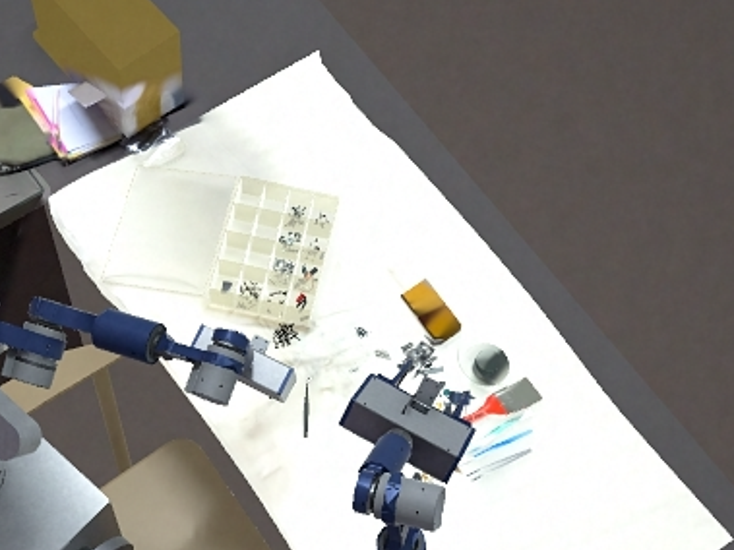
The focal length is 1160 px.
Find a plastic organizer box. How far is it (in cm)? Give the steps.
Pixel: (241, 227)
Endpoints: (118, 218), (324, 260)
Size in pixels = sqrt((324 - 118)^2 + (260 - 218)^2) = 210 px
Physical size: about 38.6 cm
Depth = focal length * physical size / size in pixels = 1160 * 38.6 / 210 = 213.2 cm
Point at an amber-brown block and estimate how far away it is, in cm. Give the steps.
Pixel: (434, 320)
Endpoints: (411, 288), (449, 338)
Size in pixels = sqrt((449 - 411)^2 + (338 - 288)^2) = 63 px
Physical size: about 11.2 cm
Depth = focal length * physical size / size in pixels = 1160 * 11.2 / 63 = 206.2 cm
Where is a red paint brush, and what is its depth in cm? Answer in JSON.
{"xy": [512, 394], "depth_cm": 198.7}
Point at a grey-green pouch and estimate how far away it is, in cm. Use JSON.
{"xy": [4, 119], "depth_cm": 218.1}
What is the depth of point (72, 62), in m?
2.160
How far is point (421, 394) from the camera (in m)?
1.485
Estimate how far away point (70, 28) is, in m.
2.048
